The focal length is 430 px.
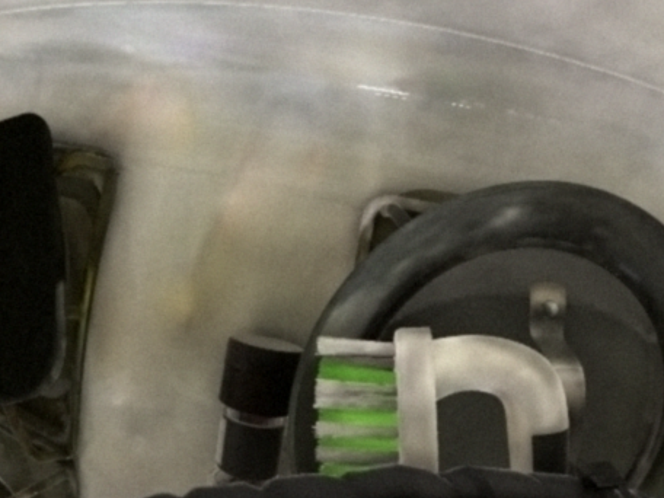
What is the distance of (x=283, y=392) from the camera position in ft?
0.673

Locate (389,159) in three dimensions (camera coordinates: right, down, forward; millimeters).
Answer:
(33, -52, 246)

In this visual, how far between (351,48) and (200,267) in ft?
0.497

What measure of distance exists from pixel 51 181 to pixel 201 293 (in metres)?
0.115

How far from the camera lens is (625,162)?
222mm

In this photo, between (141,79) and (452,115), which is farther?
(141,79)

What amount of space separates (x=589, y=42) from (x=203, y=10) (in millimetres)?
186

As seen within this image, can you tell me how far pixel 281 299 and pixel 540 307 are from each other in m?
0.140

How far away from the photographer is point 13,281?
0.719 ft

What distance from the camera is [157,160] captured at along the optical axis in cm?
26.2

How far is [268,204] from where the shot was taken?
0.824 feet

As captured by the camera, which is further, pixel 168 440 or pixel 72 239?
pixel 72 239

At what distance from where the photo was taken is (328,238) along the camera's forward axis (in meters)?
0.246

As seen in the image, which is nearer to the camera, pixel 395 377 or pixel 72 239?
pixel 395 377

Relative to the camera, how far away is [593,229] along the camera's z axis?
6.77 inches

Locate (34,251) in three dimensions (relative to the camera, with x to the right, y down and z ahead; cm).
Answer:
(-18.1, 0.4, 22.1)

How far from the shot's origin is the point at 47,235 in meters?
0.221
